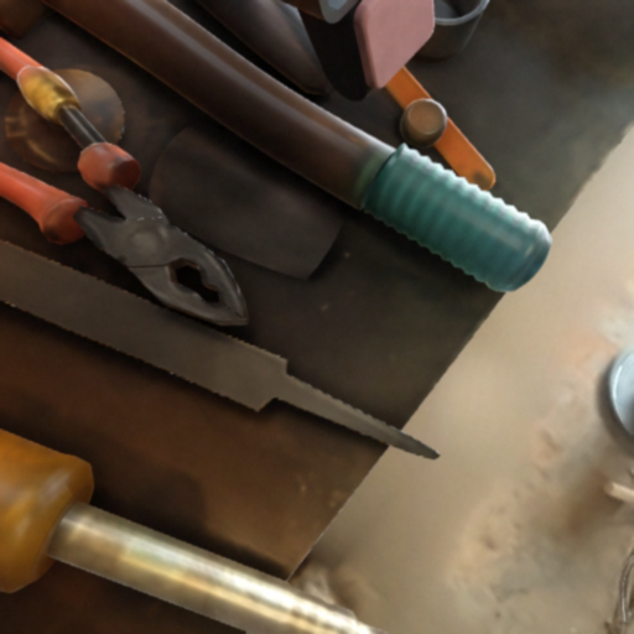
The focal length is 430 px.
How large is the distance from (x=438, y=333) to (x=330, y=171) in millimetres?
88

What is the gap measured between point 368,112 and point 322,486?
7.12 inches

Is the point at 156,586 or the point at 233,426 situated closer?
the point at 156,586

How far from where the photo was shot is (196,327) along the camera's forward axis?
18.5cm

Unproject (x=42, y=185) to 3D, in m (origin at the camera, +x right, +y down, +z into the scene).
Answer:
(-0.117, -0.056, 0.184)

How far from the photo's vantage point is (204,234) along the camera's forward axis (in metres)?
0.20

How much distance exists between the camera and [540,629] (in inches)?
34.25

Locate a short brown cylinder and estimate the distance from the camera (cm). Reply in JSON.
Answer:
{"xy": [427, 126], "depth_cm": 20.6}

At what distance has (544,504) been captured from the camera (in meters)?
0.92

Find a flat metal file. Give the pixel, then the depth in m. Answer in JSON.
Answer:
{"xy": [109, 317], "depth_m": 0.182}

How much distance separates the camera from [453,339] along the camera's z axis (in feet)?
0.65

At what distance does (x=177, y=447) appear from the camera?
7.17 inches

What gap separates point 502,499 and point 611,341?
44.6 centimetres

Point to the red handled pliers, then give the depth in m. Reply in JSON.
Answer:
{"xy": [138, 245], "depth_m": 0.181}

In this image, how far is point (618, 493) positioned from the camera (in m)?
0.93

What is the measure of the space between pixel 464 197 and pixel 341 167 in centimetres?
5.2

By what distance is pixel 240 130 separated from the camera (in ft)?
0.62

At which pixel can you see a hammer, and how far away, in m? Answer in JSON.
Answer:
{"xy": [442, 196], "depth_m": 0.174}

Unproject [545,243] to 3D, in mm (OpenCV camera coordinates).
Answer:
(91, -29, 171)

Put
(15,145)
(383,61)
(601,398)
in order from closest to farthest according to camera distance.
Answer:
1. (383,61)
2. (15,145)
3. (601,398)

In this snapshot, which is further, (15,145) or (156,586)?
(15,145)
